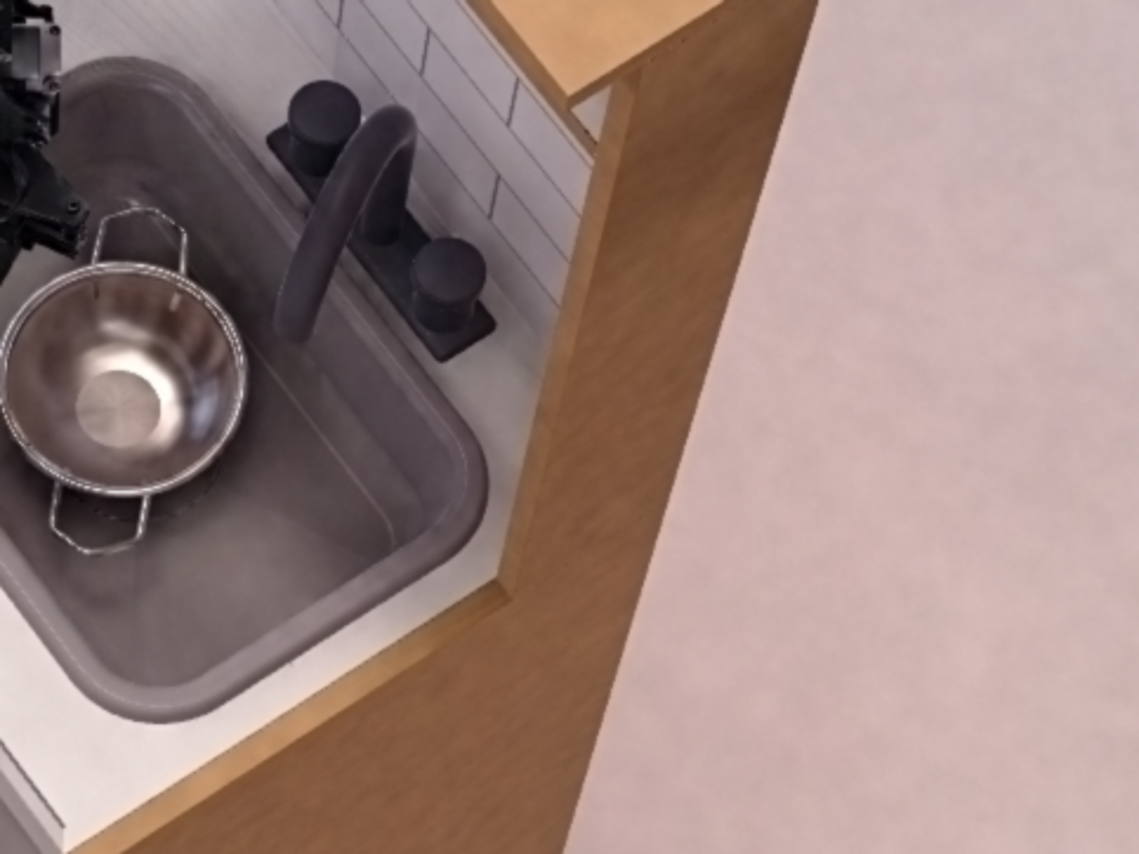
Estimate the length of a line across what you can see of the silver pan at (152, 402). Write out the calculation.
True size ≈ 9.8 cm
Edge pixels: (28, 298), (209, 465)
Size in pixels = √((209 - 28)² + (465 - 298)²) = 246 px
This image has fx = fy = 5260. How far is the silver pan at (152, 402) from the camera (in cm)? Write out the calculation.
Depth = focal length · true size / size in pixels = 5260 · 9.8 / 246 = 209.5 cm
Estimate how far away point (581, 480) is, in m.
1.887
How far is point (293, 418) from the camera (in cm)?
204.1
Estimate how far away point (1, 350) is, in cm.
201.0
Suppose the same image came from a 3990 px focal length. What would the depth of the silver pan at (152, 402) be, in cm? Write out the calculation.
Depth = focal length · true size / size in pixels = 3990 · 9.8 / 246 = 159.0 cm
